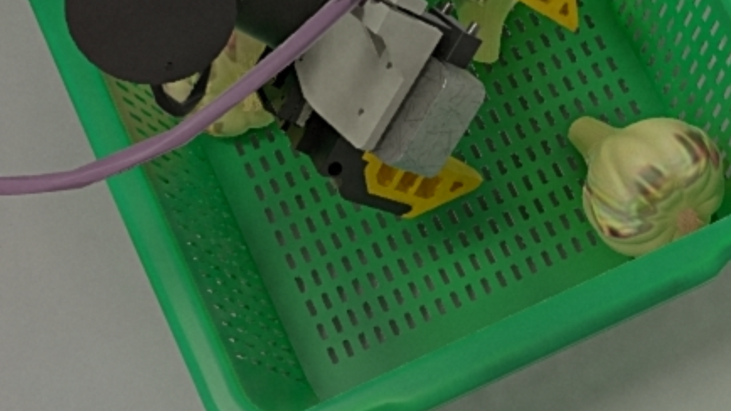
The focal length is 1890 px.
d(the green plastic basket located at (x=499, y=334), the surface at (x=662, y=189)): 110 millimeters
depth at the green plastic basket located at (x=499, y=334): 724 millimeters
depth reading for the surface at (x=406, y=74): 670 millimeters
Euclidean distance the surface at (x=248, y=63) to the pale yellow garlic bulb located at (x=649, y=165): 179 millimeters
